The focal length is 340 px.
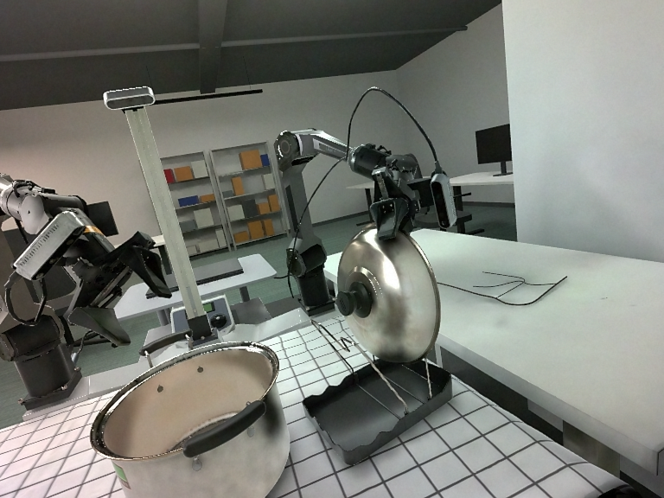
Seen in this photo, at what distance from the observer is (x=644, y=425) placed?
41.3 cm

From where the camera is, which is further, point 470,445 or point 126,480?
point 470,445

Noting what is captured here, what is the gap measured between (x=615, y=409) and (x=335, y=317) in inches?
21.97

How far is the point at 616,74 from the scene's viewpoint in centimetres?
86.2

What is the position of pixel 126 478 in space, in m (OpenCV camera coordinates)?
(-0.217, 0.243, 0.364)

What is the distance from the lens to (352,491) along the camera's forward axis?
15.74 inches

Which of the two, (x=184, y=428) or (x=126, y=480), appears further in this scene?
(x=184, y=428)

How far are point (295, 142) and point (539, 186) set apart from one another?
86.4 centimetres

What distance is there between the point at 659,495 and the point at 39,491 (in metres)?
1.54

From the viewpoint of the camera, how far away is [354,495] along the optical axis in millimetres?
394

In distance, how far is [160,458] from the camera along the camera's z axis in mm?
338

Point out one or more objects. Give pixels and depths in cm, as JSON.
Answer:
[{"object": "dark grey rack", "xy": [360, 422], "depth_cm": 50.0}, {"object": "silver pot lid", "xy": [389, 313], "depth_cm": 45.6}]

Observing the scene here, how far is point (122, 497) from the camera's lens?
0.45 meters

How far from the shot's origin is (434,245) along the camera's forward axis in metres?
1.36

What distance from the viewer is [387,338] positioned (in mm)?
470

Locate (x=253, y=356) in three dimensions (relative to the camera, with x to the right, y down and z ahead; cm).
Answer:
(-11.9, 16.4, 52.6)

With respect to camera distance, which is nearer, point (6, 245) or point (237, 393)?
point (237, 393)

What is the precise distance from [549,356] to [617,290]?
0.32m
